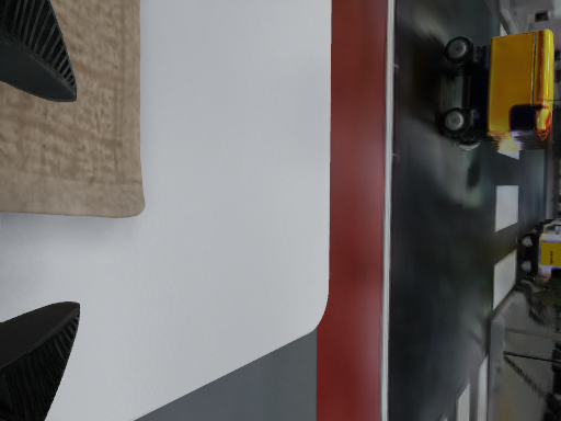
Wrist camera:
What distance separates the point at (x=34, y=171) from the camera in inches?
8.9 in.
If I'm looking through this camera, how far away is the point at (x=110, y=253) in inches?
That's 11.1 in.
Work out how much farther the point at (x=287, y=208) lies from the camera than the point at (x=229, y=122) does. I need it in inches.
The gap is 2.8 in.
